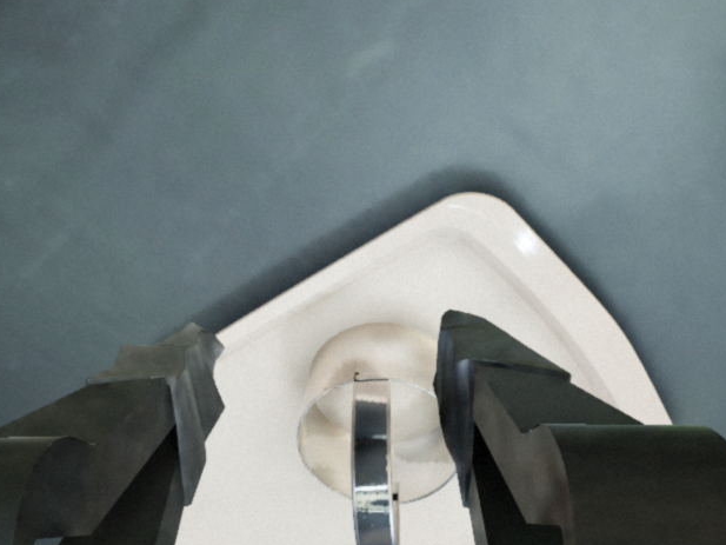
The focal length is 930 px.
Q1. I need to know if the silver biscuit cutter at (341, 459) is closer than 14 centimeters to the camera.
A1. No

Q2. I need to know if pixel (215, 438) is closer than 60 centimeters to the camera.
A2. Yes

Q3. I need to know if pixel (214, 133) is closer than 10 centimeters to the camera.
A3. No

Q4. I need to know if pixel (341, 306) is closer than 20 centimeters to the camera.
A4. No

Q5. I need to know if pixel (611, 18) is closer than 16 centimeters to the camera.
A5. No

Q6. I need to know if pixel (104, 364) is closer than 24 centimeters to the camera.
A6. No

